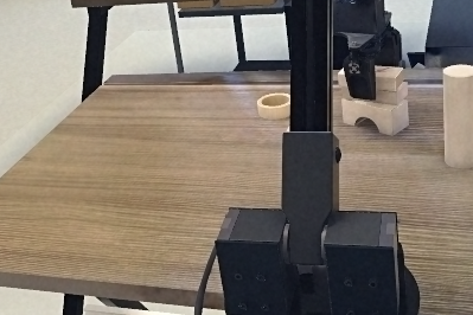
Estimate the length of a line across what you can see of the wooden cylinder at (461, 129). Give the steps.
Physical size ~ 9.5 cm
Edge pixels: (461, 65), (461, 167)
Apparent size = 167 - 65 = 102 px
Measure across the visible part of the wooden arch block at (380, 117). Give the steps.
Physical size ~ 6.8 cm
Edge pixels: (342, 116), (408, 118)
Apparent size = sqrt((408 - 342)**2 + (118 - 116)**2) = 66 px
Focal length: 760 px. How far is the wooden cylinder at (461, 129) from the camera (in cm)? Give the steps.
Depth = focal length * physical size / apparent size = 760 * 9.5 / 102 = 70.8 cm
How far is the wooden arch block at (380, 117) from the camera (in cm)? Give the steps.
Depth = focal length * physical size / apparent size = 760 * 6.8 / 66 = 78.3 cm
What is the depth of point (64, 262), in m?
0.650
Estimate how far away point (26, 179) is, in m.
0.806
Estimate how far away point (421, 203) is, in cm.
65.5
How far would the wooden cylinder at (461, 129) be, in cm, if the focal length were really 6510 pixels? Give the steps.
Depth = focal length * physical size / apparent size = 6510 * 9.5 / 102 = 606.3 cm
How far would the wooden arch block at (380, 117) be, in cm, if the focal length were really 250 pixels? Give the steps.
Depth = focal length * physical size / apparent size = 250 * 6.8 / 66 = 25.8 cm
